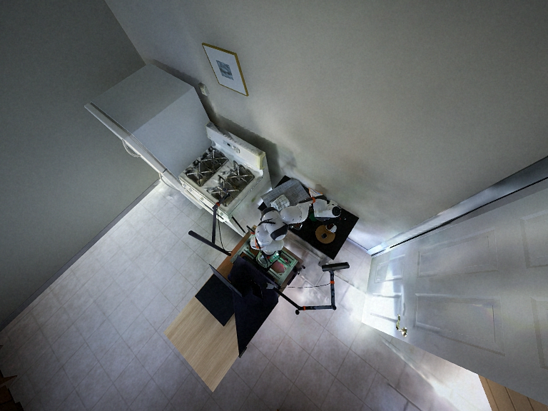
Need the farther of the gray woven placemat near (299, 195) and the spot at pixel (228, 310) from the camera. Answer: The gray woven placemat near (299, 195).
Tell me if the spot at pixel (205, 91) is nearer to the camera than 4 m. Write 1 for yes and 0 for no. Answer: 1
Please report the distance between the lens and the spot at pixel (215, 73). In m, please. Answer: 1.50 m.
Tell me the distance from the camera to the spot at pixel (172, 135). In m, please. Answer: 1.79 m.
